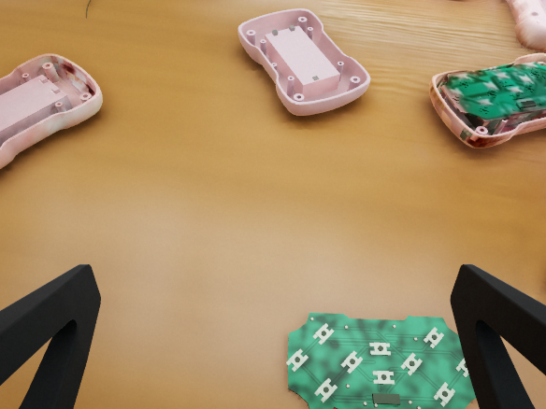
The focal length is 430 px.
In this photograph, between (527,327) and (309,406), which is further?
(309,406)

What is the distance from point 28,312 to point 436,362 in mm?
146

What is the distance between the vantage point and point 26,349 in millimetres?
85

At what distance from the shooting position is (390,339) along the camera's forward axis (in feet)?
0.566

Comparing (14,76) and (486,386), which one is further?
(14,76)

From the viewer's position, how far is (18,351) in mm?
82

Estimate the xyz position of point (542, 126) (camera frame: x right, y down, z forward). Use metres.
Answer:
(0.149, -0.043, 0.237)

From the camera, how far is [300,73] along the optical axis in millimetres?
249

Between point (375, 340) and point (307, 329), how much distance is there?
0.092 feet

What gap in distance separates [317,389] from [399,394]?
0.031m

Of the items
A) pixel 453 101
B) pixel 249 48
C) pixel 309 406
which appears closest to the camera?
pixel 309 406

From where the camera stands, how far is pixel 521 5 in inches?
11.91

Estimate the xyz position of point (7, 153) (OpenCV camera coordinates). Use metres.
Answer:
(-0.133, -0.026, 0.213)

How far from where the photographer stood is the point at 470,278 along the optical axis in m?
0.109

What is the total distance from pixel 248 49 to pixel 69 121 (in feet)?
0.372

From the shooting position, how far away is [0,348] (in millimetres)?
77

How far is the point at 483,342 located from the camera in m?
0.105

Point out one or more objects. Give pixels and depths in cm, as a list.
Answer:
- pale pink bottom housing (320,62): 25.6 cm
- green circuit board (321,350): 16.9 cm
